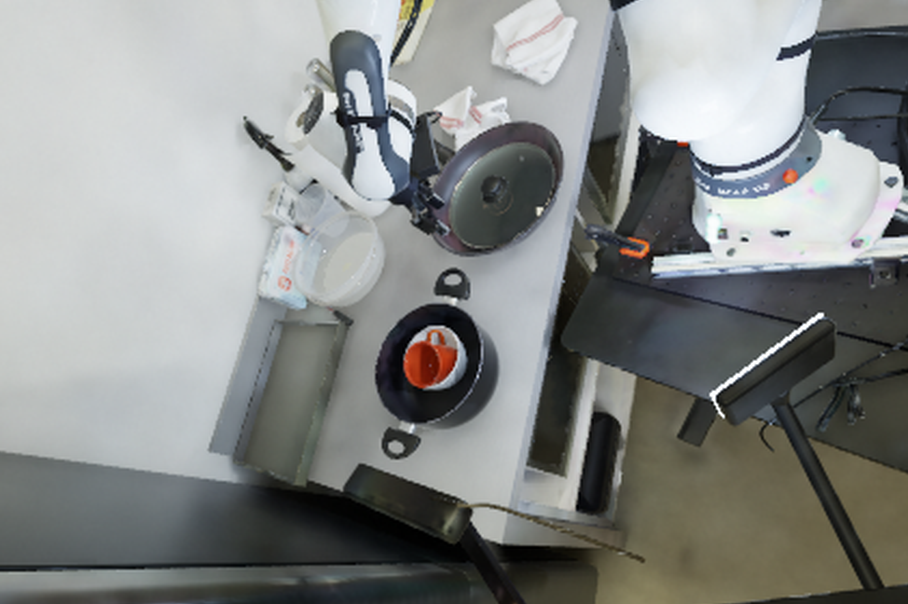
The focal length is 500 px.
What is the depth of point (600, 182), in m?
1.25
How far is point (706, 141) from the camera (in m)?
0.56
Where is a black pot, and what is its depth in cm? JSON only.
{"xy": [428, 406], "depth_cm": 104.3}
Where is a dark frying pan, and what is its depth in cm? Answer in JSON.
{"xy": [512, 130], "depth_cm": 107.3}
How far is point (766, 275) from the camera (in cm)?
70.2
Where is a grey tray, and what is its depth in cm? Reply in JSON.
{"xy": [285, 387], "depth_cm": 133.3}
